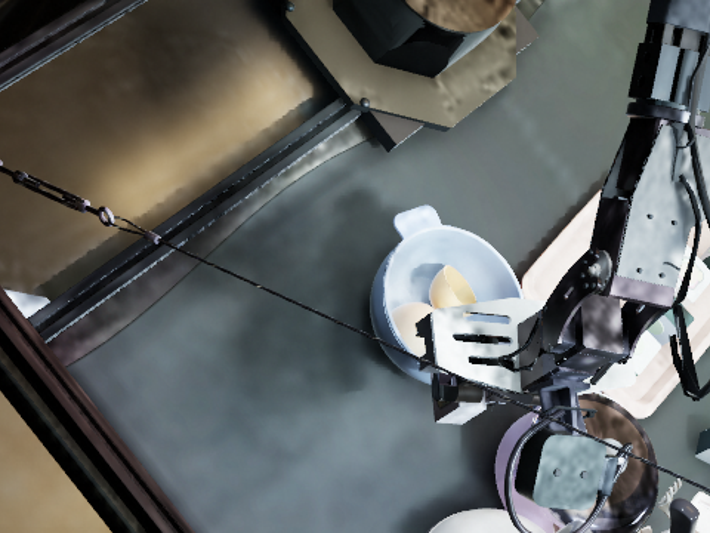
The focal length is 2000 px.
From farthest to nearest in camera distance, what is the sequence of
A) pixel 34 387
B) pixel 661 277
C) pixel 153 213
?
pixel 153 213, pixel 34 387, pixel 661 277

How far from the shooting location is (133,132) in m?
1.464

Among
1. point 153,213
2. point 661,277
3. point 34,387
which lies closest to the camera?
point 661,277

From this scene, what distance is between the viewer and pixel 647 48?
120.3 centimetres

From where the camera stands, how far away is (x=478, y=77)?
5.198ft

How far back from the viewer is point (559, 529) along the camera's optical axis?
57.05 inches

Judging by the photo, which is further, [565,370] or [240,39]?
[240,39]

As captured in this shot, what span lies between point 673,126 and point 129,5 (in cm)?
47.2

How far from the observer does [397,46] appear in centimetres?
151.7

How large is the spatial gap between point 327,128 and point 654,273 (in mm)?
395

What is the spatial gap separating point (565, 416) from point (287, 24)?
0.425 metres

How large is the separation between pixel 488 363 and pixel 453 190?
30.8cm

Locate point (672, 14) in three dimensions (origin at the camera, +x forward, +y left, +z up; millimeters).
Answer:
(1190, -189, 150)

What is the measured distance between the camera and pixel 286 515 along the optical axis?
55.50 inches

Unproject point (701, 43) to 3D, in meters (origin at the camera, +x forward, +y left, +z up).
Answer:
(1.210, -0.210, 0.135)

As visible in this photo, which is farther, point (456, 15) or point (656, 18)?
point (456, 15)

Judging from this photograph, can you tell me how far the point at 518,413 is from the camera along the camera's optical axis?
1529 millimetres

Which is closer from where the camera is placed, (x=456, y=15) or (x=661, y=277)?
(x=661, y=277)

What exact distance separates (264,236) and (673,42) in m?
0.397

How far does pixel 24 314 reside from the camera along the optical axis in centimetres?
135.3

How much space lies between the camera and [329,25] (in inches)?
60.40

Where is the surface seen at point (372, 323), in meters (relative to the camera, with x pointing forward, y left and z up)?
(1.498, -0.013, -0.043)

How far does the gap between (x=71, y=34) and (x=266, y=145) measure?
0.564 feet
